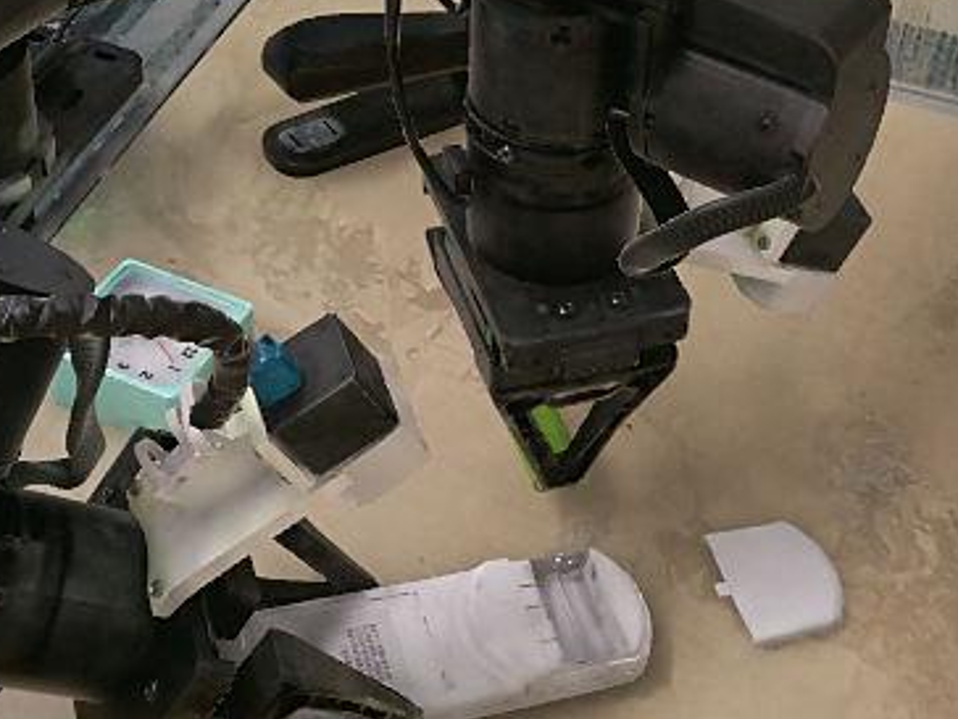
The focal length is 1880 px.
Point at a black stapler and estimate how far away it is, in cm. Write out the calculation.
Pixel: (319, 51)
Edge pixels: (311, 19), (338, 168)
Size in the image = sqrt((338 - 311)^2 + (168 - 19)^2) = 151 px
Physical size ≈ 6.7 cm
Distance from the camera = focal length * physical size / size in the image = 1880 * 6.7 / 151 = 83.4 cm
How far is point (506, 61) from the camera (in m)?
0.561
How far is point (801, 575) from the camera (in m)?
0.686
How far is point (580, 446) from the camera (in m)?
0.670
